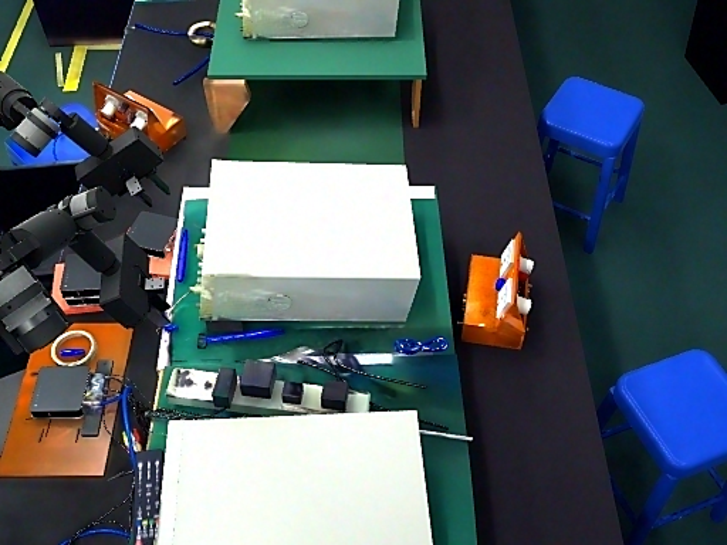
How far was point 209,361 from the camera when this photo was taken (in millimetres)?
1656

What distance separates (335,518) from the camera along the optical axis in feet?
4.187

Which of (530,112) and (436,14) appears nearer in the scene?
(530,112)

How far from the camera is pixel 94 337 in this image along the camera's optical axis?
1890mm

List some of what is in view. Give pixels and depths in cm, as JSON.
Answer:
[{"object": "black power adapters", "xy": [256, 373], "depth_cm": 153.5}, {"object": "oscilloscope", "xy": [351, 244], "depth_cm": 164.2}]

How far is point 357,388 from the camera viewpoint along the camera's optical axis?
5.252 ft

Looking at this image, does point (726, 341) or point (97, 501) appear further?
point (726, 341)

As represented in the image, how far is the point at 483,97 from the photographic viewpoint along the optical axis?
8.010 feet

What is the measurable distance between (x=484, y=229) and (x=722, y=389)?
699 millimetres

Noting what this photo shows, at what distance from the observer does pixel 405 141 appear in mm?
2320

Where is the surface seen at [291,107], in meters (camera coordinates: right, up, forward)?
(-0.202, 0.465, 2.409)

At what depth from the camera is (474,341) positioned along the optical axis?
6.201 feet

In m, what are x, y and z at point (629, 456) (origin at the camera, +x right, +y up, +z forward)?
(0.772, -0.533, 2.485)

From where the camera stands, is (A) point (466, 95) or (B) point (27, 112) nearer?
(B) point (27, 112)

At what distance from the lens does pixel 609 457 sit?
2481 millimetres

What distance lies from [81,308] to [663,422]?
1.381m

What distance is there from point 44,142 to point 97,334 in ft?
1.583

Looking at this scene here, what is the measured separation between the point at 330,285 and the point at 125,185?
0.503 meters
